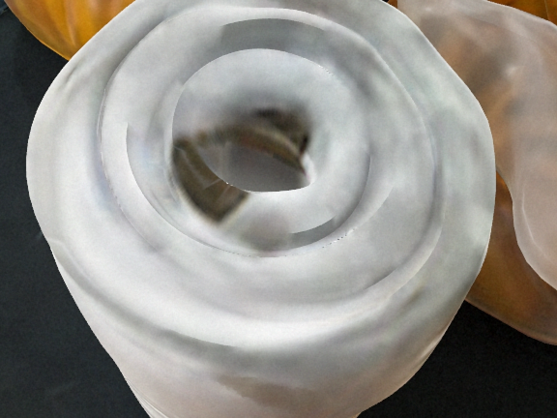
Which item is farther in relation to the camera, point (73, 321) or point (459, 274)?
point (73, 321)

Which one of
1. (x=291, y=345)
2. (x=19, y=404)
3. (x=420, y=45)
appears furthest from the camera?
(x=19, y=404)

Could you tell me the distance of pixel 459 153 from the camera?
12.1 centimetres

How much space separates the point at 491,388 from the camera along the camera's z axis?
269mm

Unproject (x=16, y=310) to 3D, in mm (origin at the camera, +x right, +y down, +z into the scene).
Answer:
(-111, 43, 276)

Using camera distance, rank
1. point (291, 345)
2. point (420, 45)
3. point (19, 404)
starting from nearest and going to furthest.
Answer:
point (291, 345) → point (420, 45) → point (19, 404)

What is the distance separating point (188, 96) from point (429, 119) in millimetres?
46

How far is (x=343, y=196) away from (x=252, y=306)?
25 millimetres

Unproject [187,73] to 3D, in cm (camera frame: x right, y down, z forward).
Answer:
(-1.8, -2.6, 12.7)

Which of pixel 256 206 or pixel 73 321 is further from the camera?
pixel 73 321

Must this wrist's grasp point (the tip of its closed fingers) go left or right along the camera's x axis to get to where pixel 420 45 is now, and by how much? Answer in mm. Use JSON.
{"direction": "right", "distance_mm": 26}

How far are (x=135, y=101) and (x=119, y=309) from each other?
39 millimetres

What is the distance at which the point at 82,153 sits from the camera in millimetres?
117

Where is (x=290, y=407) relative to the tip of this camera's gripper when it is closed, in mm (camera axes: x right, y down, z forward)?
(0, 12, 29)

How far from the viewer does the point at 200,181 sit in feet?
0.38

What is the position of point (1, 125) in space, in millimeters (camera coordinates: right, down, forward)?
(-134, -41, 316)

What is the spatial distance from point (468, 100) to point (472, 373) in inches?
6.89

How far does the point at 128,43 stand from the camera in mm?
130

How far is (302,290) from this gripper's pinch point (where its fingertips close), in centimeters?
2.3

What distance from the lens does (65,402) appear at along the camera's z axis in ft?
0.85

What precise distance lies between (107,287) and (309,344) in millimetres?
34

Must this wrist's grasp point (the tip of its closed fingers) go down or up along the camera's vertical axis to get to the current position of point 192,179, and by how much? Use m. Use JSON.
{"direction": "up", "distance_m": 0.029}

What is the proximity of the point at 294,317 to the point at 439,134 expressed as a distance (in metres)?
0.04

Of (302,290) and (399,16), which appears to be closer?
(302,290)

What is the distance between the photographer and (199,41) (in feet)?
0.42

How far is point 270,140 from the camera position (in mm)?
139

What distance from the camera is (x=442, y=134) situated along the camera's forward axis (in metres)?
0.12
